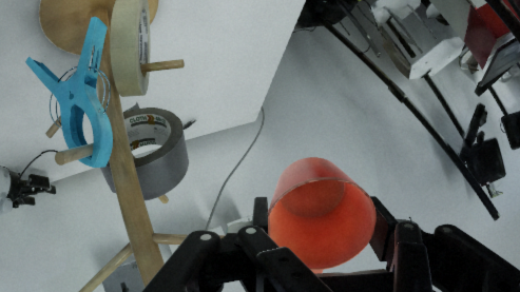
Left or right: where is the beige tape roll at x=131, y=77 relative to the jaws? left
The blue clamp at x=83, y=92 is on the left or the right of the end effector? left
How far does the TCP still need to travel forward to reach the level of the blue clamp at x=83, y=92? ~4.2 centimeters
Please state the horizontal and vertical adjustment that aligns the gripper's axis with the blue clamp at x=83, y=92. 16.5 centimeters to the left / 7.2 centimeters up
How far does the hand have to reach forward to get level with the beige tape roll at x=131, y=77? ~10.7 centimeters
